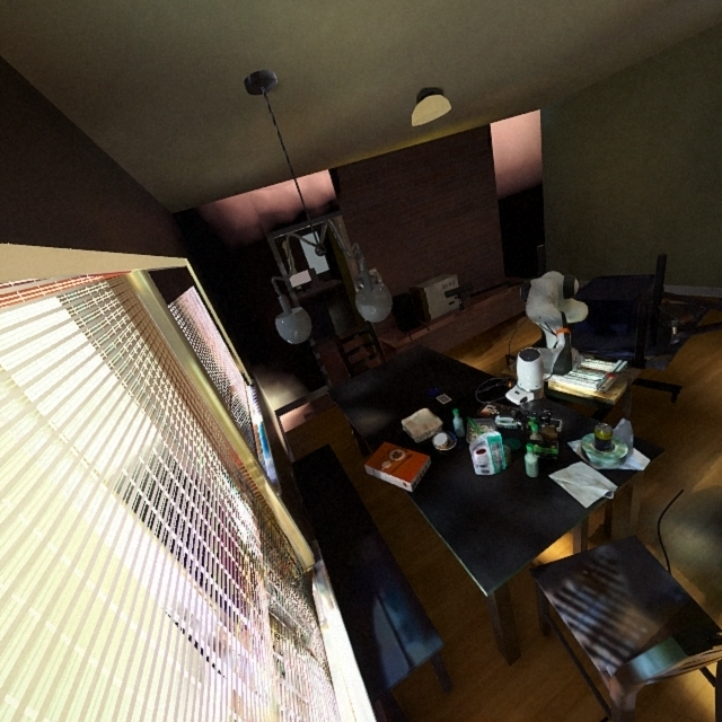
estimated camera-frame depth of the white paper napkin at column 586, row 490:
1.17 m
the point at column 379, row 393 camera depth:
2.27 m
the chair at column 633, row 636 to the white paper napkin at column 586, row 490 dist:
0.45 m
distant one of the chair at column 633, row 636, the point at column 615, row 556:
The point at column 615, row 556
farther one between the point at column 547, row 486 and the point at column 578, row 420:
The point at column 578, row 420
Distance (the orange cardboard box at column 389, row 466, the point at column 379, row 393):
0.79 m
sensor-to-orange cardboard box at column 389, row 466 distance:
1.53 m
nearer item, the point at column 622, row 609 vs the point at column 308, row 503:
The point at column 622, row 609
